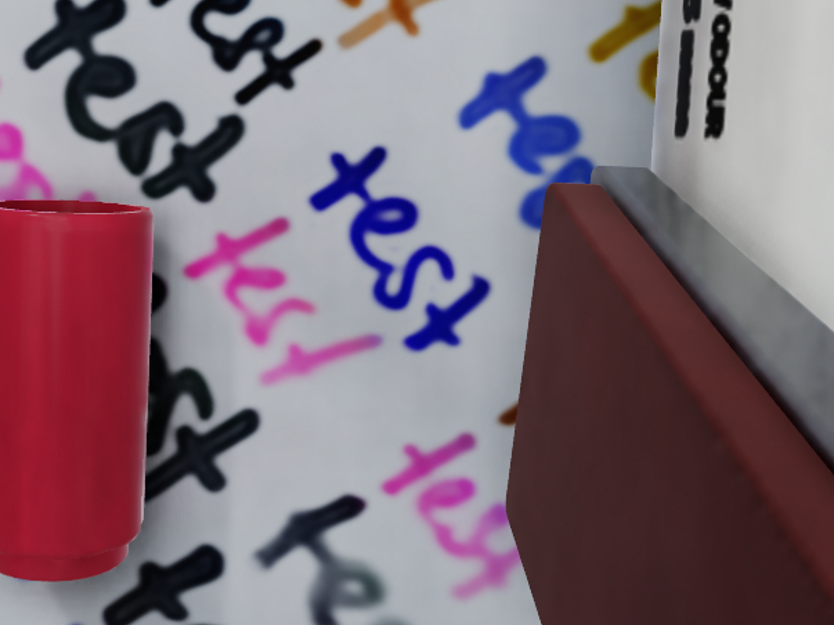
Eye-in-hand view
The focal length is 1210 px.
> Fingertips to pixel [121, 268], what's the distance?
33 millimetres, roughly.
